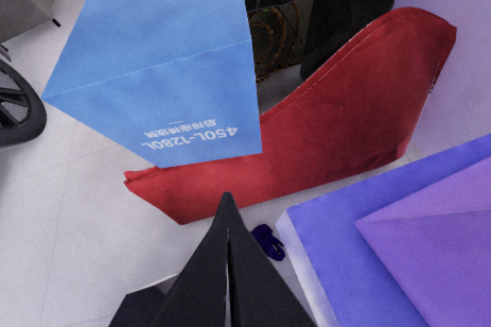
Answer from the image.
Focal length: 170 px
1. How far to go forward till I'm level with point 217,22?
0.194 metres
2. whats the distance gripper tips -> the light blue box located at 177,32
0.227 metres
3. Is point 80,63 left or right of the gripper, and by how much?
left by 0.213 metres
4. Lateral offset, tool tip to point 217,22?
left by 0.010 metres
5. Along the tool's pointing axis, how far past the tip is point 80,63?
0.212 metres
